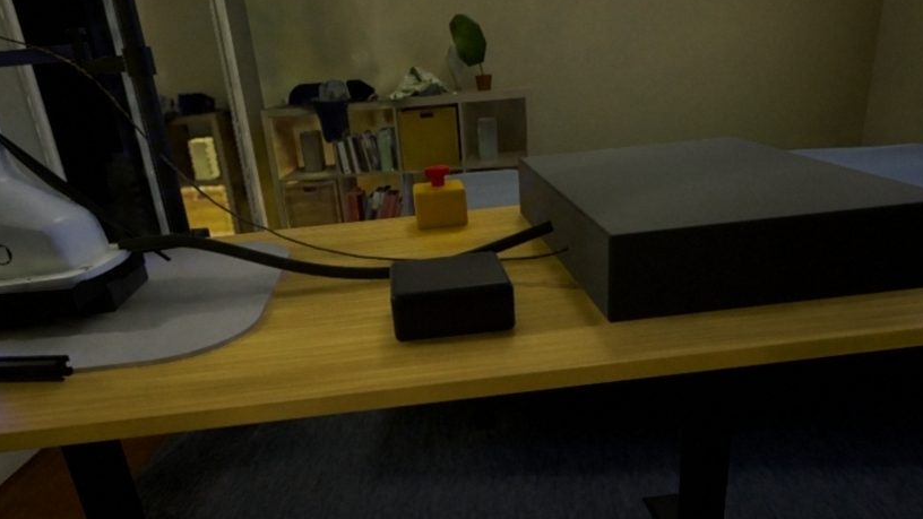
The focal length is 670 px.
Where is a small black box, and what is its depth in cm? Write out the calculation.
Position in the image: (443, 287)
Edges: (390, 303), (513, 289)
Apparent size = sqrt((513 - 390)**2 + (303 - 289)**2) = 124 px
Real size ~ 11.8 cm
Distance = focal length * real size / apparent size = 670 * 11.8 / 124 = 63.8 cm
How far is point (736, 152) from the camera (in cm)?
95.1
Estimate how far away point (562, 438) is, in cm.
181.4
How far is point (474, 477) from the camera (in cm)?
168.4
